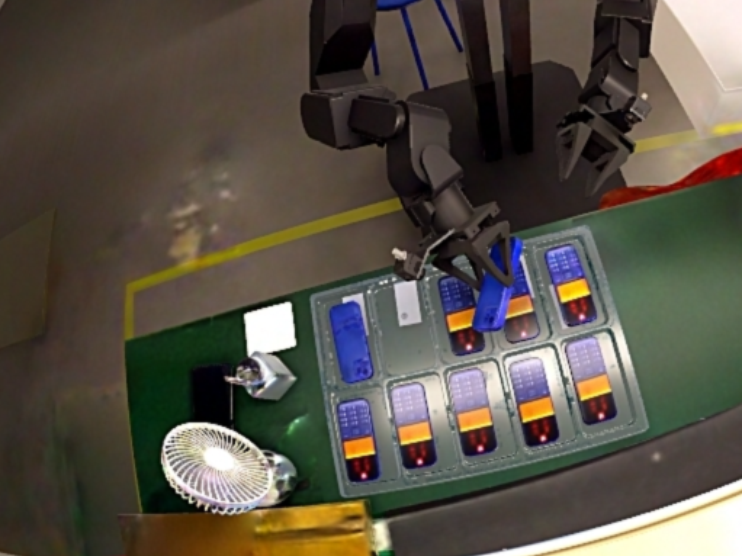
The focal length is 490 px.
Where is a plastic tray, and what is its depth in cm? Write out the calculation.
Position in the image: (404, 346)
Edge pixels: (323, 402), (621, 328)
Apparent span = sqrt((621 - 323)^2 + (402 - 328)^2) = 307 px
Actual span ≈ 47.0 cm
Depth = focal length * actual span / apparent span = 490 * 47.0 / 307 = 75.0 cm
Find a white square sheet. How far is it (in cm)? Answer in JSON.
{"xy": [269, 330], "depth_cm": 80.5}
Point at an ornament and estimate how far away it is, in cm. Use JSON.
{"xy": [278, 379], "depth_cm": 71.1}
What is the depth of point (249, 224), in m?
1.773
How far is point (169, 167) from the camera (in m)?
1.956
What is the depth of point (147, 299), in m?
1.754
